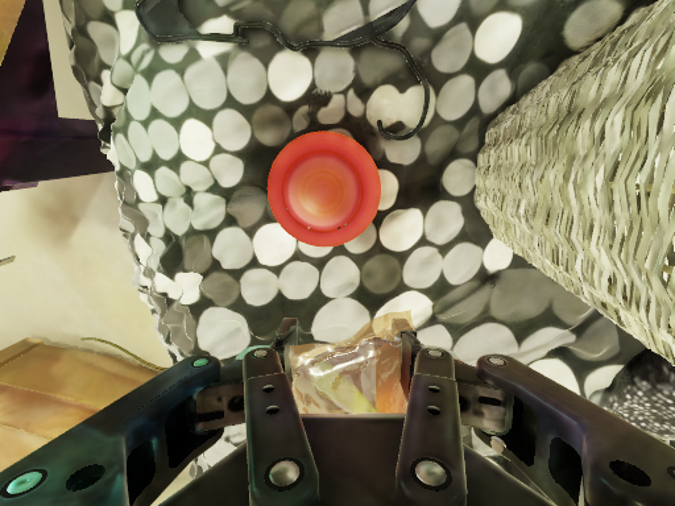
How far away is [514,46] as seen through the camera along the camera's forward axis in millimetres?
315

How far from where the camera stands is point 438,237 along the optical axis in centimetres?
37.7

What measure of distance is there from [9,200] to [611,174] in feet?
5.71

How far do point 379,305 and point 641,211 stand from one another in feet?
0.94

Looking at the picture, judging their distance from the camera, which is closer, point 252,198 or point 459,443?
point 459,443

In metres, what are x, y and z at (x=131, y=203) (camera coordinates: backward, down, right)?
(-0.432, -0.067, -0.280)

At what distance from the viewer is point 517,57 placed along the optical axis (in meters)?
0.32

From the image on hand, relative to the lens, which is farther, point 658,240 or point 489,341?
point 489,341

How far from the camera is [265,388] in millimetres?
80

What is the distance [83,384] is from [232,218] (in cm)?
131.9

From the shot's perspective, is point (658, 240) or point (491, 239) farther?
point (491, 239)

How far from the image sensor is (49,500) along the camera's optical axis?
0.181ft

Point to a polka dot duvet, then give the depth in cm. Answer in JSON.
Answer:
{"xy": [201, 237], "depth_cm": 40.6}

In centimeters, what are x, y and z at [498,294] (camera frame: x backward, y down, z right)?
(-40.1, 5.2, 20.4)

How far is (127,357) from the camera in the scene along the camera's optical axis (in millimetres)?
1427

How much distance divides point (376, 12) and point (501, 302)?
13.97 inches

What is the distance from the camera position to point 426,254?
0.39 metres

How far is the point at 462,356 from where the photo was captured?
1.436ft
